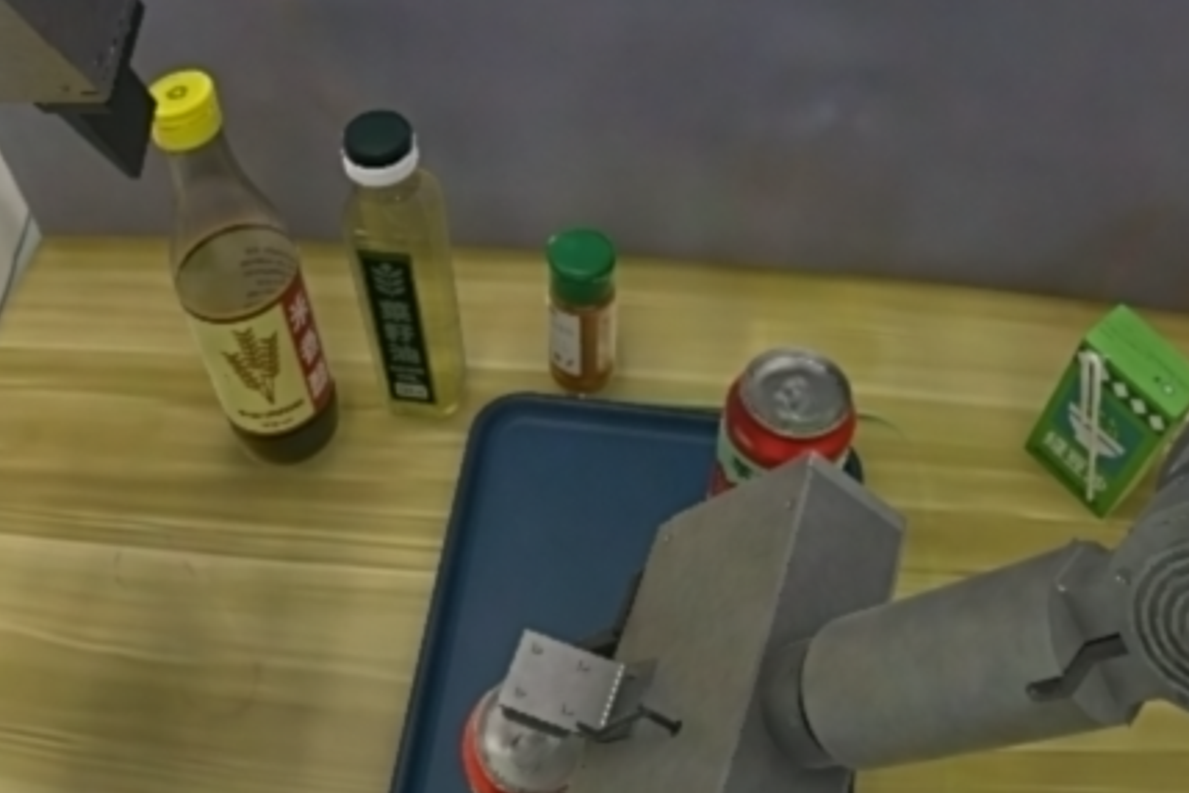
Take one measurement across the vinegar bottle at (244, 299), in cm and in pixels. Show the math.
Actual span ≈ 6.0 cm
Edge pixels: (188, 323), (304, 276)
Apparent span = sqrt((304 - 188)^2 + (323 - 276)^2) = 125 px
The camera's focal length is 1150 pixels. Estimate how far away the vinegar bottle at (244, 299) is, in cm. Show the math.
Distance = focal length * actual span / apparent span = 1150 * 6.0 / 125 = 55.2 cm
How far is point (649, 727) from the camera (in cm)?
33.7
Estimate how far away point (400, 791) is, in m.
0.52
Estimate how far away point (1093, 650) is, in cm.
23.1
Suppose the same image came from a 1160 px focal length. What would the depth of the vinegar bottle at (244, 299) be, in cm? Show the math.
Distance = focal length * actual span / apparent span = 1160 * 6.0 / 125 = 55.7 cm
